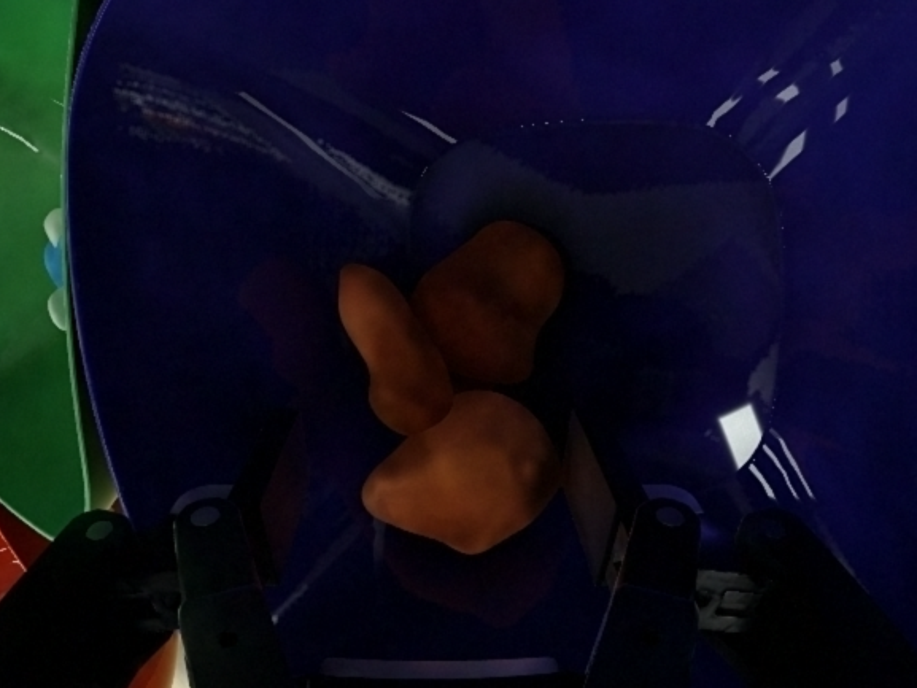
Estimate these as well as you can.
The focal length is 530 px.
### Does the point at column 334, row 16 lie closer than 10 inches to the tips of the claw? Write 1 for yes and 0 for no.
1

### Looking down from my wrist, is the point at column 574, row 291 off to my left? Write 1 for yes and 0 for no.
0

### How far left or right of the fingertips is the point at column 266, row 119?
Left: 1.7 inches.

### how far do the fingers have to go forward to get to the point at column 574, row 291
0.8 inches.

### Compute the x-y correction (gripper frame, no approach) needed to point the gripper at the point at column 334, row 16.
Left: 0.9 inches, up: 4.0 inches.

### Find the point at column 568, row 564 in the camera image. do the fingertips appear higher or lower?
Higher.

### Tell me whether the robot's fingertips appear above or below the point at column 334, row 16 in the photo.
Below.

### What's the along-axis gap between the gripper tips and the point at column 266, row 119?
0.9 inches.

